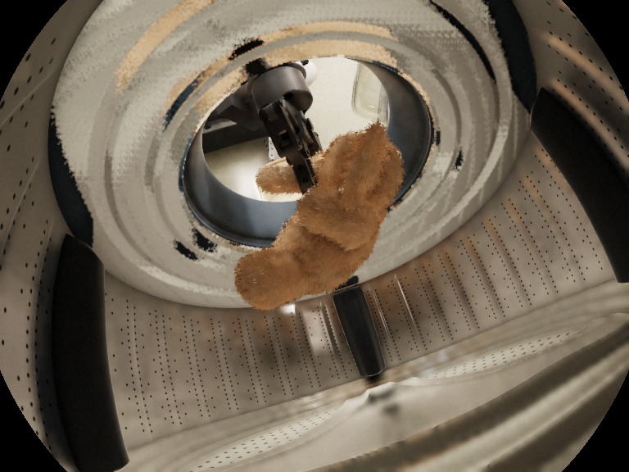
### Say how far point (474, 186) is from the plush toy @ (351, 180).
23.9 centimeters

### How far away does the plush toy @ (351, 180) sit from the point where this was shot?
17.2 centimeters

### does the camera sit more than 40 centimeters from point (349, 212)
No

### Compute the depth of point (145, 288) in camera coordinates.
24.4 centimeters

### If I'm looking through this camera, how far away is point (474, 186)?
28.7 centimeters

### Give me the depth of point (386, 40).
11.8 centimeters

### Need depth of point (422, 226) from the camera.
37.8 centimeters

